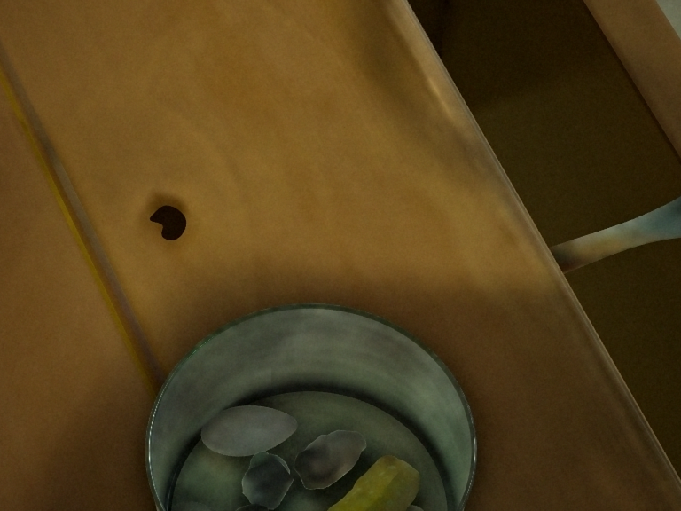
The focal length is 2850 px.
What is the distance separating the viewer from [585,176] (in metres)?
0.784

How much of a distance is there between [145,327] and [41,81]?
6.5cm

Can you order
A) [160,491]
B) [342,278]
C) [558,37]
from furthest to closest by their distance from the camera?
[558,37], [342,278], [160,491]

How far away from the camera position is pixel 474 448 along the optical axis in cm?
52.9

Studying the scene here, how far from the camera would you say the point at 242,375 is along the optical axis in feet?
1.833

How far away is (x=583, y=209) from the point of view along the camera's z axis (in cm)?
79.6

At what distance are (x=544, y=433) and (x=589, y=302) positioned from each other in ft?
0.855

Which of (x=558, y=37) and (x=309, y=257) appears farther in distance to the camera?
(x=558, y=37)

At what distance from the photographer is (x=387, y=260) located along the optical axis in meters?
0.584

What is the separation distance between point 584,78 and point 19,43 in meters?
0.196

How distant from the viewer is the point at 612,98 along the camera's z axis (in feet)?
2.429

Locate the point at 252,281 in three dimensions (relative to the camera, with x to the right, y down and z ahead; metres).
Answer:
(-0.018, 0.005, 0.581)

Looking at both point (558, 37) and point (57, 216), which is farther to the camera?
point (558, 37)

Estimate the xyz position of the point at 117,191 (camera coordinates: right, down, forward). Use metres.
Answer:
(-0.046, -0.013, 0.592)

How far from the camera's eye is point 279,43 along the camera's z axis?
61.2cm

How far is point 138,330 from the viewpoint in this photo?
575 millimetres

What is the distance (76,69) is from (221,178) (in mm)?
42
